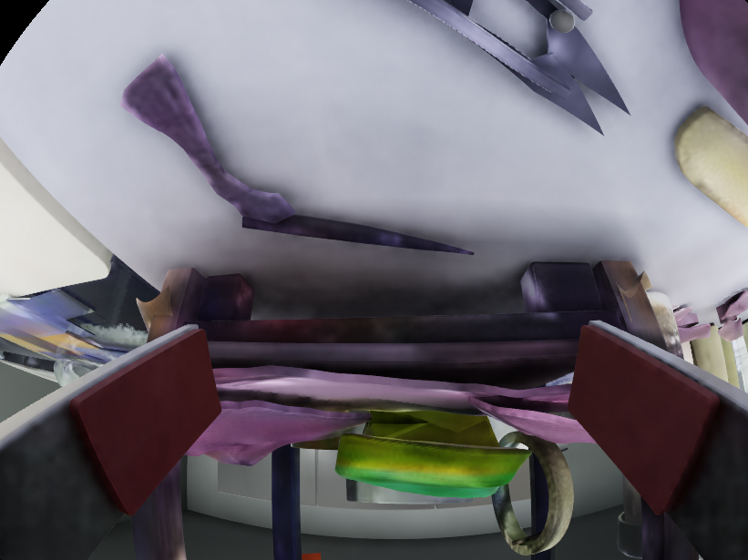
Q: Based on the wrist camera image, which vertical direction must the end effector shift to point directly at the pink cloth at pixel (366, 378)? down
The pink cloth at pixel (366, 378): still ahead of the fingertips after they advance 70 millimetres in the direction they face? no
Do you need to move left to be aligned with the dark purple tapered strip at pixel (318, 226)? yes
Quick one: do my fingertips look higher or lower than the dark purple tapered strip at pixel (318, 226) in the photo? lower
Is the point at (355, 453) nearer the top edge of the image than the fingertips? no
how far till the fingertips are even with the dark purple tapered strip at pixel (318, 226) approx. 72 millimetres
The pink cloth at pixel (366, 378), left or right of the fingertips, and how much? 10 millimetres to the left
